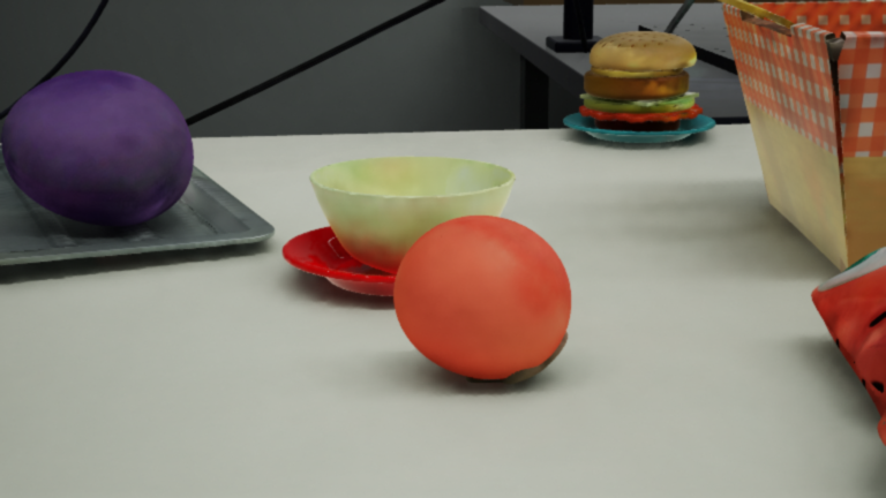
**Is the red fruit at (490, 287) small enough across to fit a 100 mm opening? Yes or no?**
yes

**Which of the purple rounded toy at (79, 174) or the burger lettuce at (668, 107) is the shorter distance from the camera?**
purple rounded toy

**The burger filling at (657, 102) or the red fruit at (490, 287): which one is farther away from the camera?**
burger filling

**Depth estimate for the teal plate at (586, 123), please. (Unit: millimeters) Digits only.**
865

